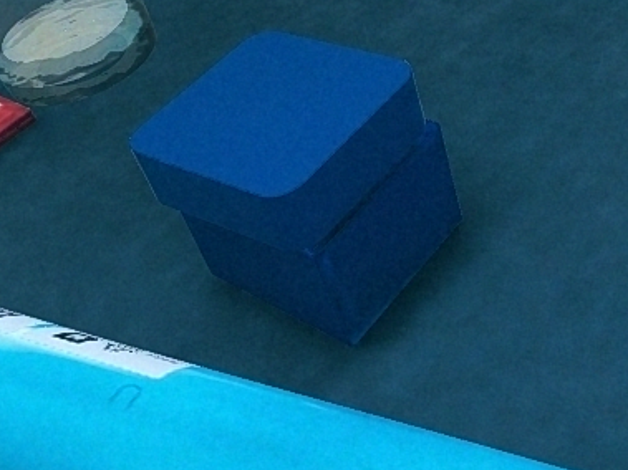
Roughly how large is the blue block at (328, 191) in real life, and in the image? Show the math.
Actual span ≈ 8.5 cm
Opposite edges: (220, 60), (406, 284)
Span in pixels = √((406 − 220)² + (284 − 60)²) = 291 px
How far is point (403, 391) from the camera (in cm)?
26.8
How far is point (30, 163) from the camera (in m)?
0.384
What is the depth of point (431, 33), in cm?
39.4
